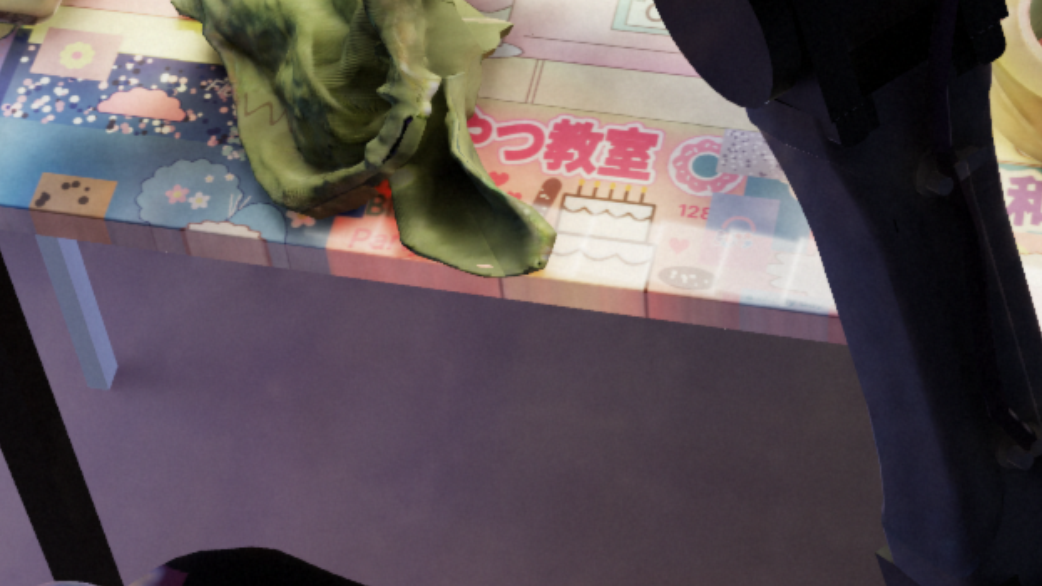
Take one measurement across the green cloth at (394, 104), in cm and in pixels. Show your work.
Actual size ≈ 11.4 cm
Opposite edges: (252, 172), (481, 63)
Apparent size = √((481 - 252)² + (172 - 63)²) = 254 px
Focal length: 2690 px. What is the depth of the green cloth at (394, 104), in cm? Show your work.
Distance from the camera = focal length · actual size / apparent size = 2690 · 11.4 / 254 = 120.7 cm
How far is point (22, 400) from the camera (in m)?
1.61
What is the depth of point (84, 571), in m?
1.76
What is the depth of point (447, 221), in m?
1.18
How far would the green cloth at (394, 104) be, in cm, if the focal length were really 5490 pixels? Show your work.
Distance from the camera = focal length · actual size / apparent size = 5490 · 11.4 / 254 = 246.4 cm
